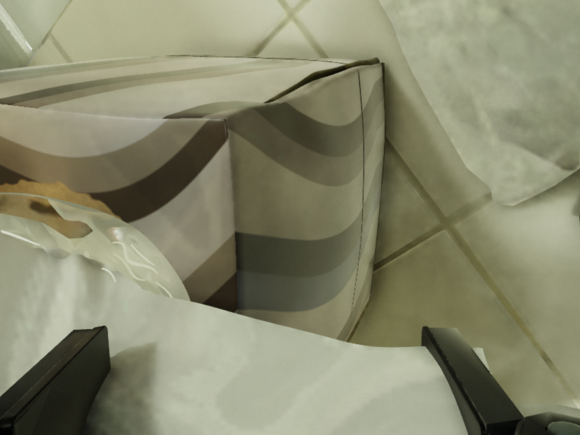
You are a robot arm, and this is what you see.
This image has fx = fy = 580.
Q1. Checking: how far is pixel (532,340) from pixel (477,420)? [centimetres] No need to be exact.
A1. 19 centimetres

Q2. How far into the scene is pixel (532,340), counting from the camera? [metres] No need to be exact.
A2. 0.25 metres

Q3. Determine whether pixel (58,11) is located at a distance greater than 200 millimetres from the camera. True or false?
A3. true

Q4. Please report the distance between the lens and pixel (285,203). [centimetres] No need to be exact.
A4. 16 centimetres

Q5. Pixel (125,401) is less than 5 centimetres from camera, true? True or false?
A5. false

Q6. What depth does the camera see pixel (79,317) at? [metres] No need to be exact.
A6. 0.14 metres

